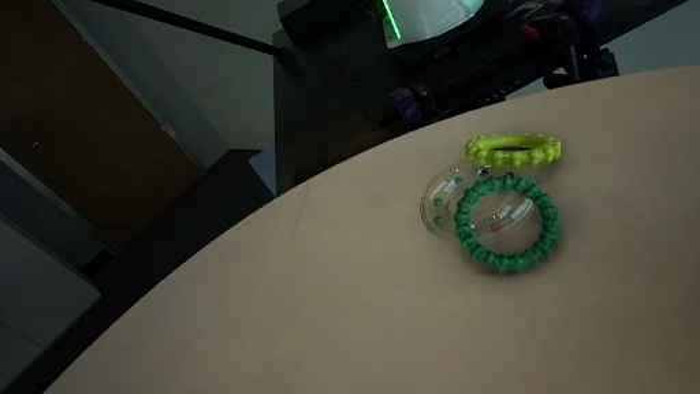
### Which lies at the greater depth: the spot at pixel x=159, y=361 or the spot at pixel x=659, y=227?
The spot at pixel x=159, y=361

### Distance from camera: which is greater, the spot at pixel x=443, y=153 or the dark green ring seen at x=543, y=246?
The spot at pixel x=443, y=153

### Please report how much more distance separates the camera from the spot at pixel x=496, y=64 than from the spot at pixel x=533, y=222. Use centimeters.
Approximately 27.9 cm

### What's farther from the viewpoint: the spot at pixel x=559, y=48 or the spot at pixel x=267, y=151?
The spot at pixel x=267, y=151

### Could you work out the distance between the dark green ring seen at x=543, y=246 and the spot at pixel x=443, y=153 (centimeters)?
Approximately 15.2 cm

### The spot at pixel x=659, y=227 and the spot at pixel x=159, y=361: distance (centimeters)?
Approximately 37.7 cm

